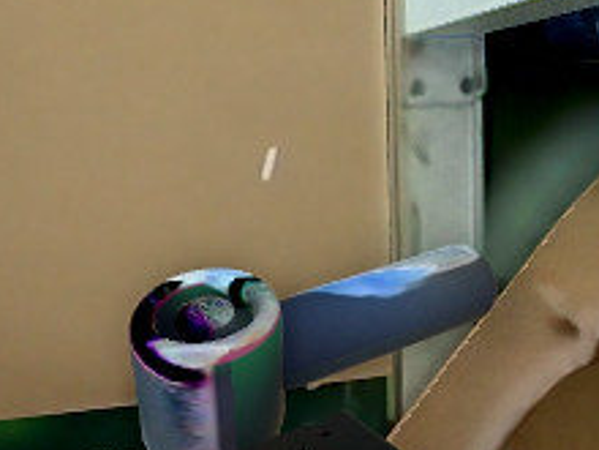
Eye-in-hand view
[request] Of the two, pixel 319,328 and the handheld appliance at 194,355, which is closest to the camera?
[reply] handheld appliance at 194,355
[request] Report the depth difference of pixel 172,246 with respect to pixel 276,345. Use cm. Number only.
[reply] 4
[request] Find which of pixel 25,170 and pixel 540,435 lies farther from the camera.
[reply] pixel 540,435
[request] Check which of pixel 110,238 and pixel 251,345 is farther from the camera.
[reply] pixel 110,238
